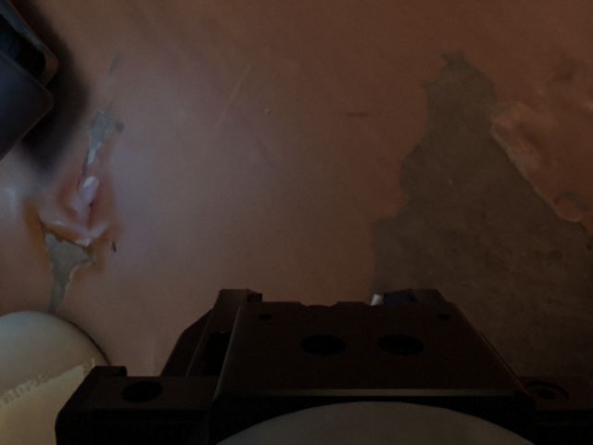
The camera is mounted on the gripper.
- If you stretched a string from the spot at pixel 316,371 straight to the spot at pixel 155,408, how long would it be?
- 3 centimetres
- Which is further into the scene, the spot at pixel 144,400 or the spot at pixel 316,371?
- the spot at pixel 144,400
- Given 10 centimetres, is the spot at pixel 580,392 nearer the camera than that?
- yes
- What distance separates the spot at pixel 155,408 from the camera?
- 7 centimetres
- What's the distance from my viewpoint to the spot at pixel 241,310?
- 8 centimetres
